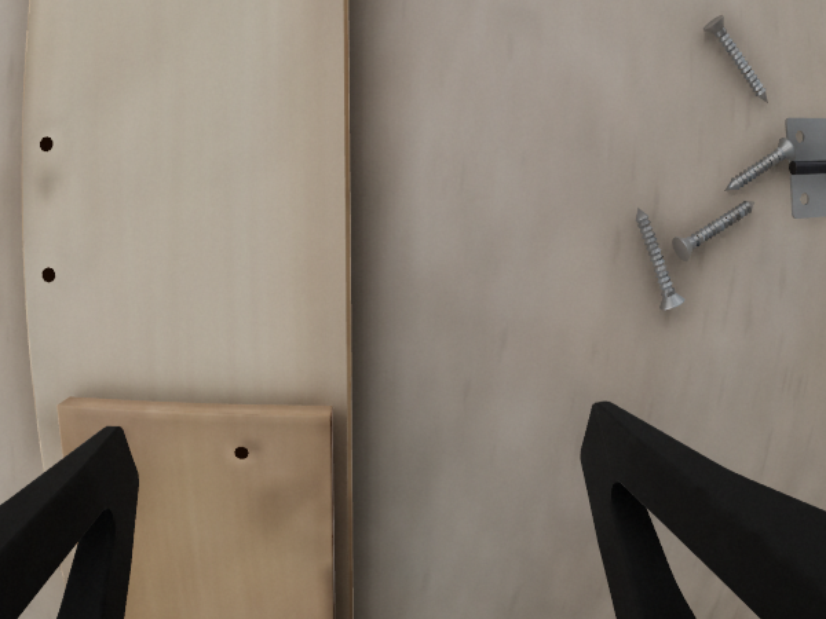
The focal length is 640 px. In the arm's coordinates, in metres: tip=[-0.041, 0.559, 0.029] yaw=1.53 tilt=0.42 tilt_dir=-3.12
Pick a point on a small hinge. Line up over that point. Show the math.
Small hinge: at (811, 178)
Going straight down, the gripper lands at: (359, 369)
Gap right in the picture ≈ 0.139 m
Gap up in the picture ≈ 0.047 m
Picture right, in the arm's axes = (cos(yaw), sin(yaw)) = (cos(1.53), sin(1.53)) = (0.041, 0.999)
Picture up, in the arm's axes = (-sin(yaw), cos(yaw)) = (-0.999, 0.041)
Move = gap right × picture right + gap up × picture up = 0.139 × (0.041, 0.999) + 0.047 × (-0.999, 0.041) = (-0.041, 0.141) m
New position = tip + move = (-0.041, 0.559) + (-0.041, 0.141) = (-0.082, 0.700) m
Distance to move = √((-0.041)² + 0.141²) = 0.147 m
Lined up already (within 0.02 m)? 0.147 ≥ 0.02, so no
